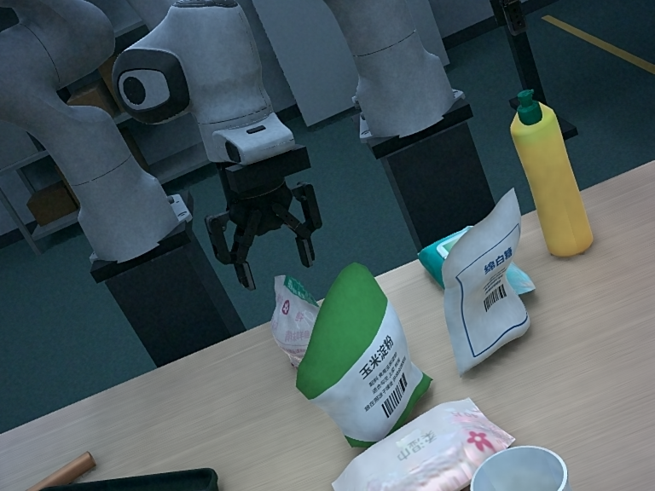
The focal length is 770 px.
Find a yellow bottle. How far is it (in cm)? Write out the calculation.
Position in the image: (569, 228)
Edges: (530, 186), (572, 173)
Size in the image = √((572 − 530)² + (186 − 173)²) = 44 px
True size ≈ 5.5 cm
Distance from the camera = focal length × true size / size in the image = 770 × 5.5 / 44 = 96.2 cm
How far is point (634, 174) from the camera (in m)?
1.16
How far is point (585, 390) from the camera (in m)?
0.81
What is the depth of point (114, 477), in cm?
101.4
